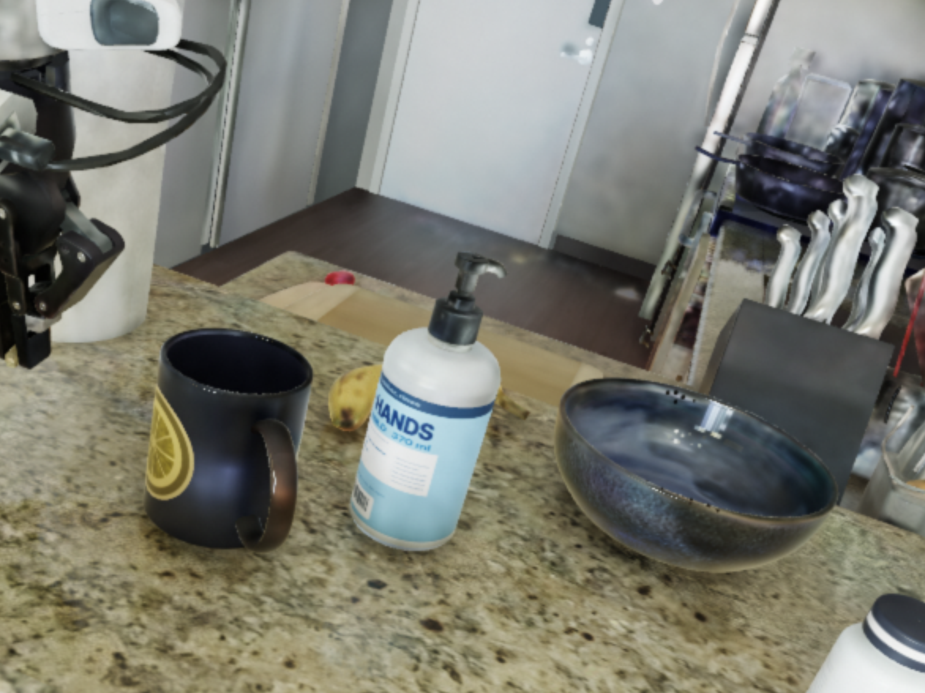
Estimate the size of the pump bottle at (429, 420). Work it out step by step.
Real span ≈ 12.6 cm
Edge pixels: (397, 549), (449, 342)
Span in pixels = √((449 − 397)² + (549 − 342)²) = 213 px
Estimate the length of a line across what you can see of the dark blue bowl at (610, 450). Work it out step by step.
Real span ≈ 17.1 cm
Edge pixels: (554, 435), (822, 524)
Span in pixels = √((822 − 554)² + (524 − 435)²) = 282 px
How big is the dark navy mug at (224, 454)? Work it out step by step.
Real span ≈ 12.7 cm
Edge pixels: (212, 547), (241, 330)
Span in pixels = √((241 − 212)² + (547 − 330)²) = 219 px
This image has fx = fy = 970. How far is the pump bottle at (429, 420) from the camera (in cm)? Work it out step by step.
Depth = focal length × real span ÷ span in pixels = 970 × 12.6 ÷ 213 = 57.4 cm
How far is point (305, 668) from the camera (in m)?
0.477
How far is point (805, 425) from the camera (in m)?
0.826
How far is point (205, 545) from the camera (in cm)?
53.9
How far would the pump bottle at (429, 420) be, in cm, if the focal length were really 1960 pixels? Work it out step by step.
Depth = focal length × real span ÷ span in pixels = 1960 × 12.6 ÷ 213 = 115.9 cm
